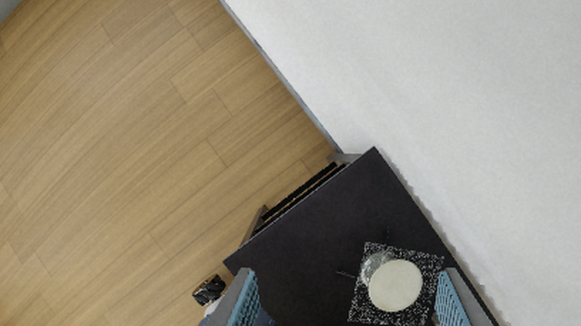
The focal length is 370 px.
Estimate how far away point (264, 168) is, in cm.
146.8
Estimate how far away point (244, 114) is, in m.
1.45
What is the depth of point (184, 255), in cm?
143.1
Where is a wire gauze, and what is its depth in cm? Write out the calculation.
Location: (402, 288)
Endpoints: (366, 296), (421, 273)
Span in pixels = sqrt((421 - 366)^2 + (296 - 273)^2) = 60 px
Actual span ≈ 10.8 cm
Distance = focal length * actual span / span in pixels = 370 * 10.8 / 60 = 66.6 cm
